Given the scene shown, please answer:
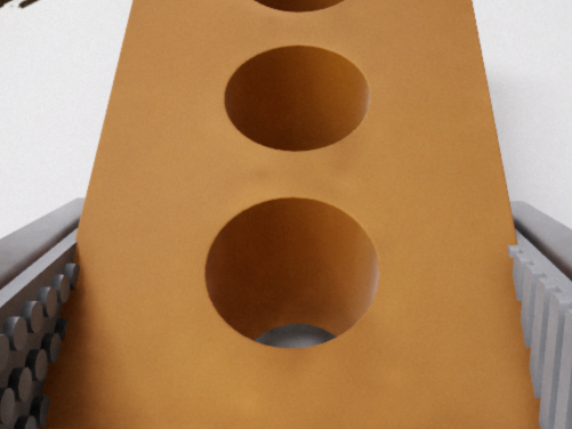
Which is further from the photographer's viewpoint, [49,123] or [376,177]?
[49,123]

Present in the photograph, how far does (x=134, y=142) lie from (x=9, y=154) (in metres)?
0.075

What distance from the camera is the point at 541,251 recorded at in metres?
0.079

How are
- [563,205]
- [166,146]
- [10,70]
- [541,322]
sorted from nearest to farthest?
[541,322] → [166,146] → [563,205] → [10,70]

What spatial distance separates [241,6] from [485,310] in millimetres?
60

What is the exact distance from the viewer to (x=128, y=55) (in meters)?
0.102

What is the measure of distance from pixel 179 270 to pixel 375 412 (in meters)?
0.027

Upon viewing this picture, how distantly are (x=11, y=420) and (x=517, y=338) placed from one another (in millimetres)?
52

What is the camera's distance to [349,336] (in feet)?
0.248

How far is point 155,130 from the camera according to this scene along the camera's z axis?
3.67 inches

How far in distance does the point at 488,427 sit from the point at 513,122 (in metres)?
0.100

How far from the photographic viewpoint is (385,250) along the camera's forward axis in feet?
0.268

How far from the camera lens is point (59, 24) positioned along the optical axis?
0.176m

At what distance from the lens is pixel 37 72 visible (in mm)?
168

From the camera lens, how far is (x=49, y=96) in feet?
0.538

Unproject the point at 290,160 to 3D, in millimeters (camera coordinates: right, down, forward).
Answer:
(1, -7, 90)

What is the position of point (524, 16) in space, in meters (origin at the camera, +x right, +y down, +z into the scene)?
(0.059, -0.049, 0.172)

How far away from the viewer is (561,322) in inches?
2.55

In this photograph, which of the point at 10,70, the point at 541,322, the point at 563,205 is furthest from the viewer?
the point at 10,70

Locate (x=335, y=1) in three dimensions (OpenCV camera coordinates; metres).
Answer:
(0.009, -0.039, 0.126)

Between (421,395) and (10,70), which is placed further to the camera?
(10,70)

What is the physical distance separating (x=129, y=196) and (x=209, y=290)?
0.62 inches
